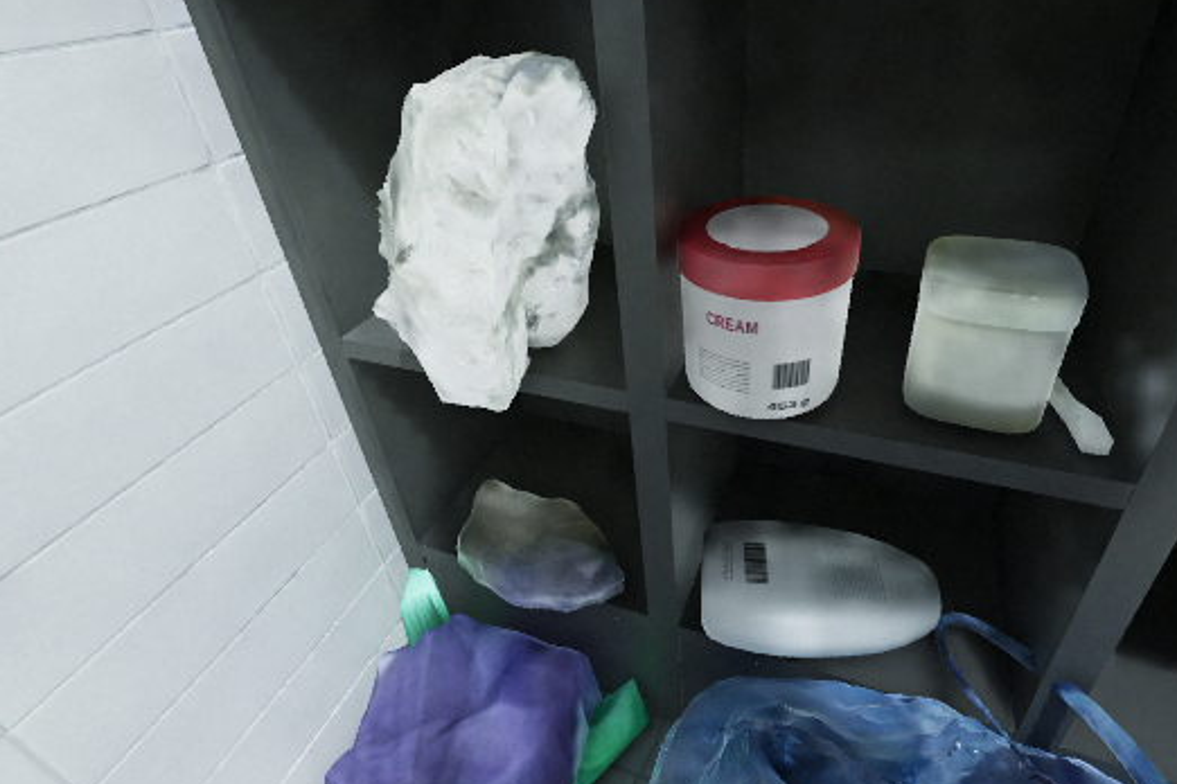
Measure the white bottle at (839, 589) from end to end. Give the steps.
Physical size ≈ 17.0 cm
Edge pixels: (701, 589), (937, 589)
Apparent size = 937 − 701 = 236 px
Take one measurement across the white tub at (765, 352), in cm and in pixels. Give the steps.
Physical size ≈ 8.3 cm
Edge pixels: (685, 346), (840, 350)
Apparent size = √((840 − 685)² + (350 − 346)²) = 155 px
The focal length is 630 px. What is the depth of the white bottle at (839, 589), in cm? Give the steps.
Depth = focal length × physical size ÷ apparent size = 630 × 17.0 ÷ 236 = 45.4 cm
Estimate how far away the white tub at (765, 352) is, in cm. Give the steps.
Depth = focal length × physical size ÷ apparent size = 630 × 8.3 ÷ 155 = 33.7 cm
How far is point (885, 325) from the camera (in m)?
0.42
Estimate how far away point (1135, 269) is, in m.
0.33
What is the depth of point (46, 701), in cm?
33.5
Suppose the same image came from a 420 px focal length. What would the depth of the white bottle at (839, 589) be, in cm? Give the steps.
Depth = focal length × physical size ÷ apparent size = 420 × 17.0 ÷ 236 = 30.3 cm
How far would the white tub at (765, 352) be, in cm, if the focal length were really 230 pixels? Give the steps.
Depth = focal length × physical size ÷ apparent size = 230 × 8.3 ÷ 155 = 12.3 cm
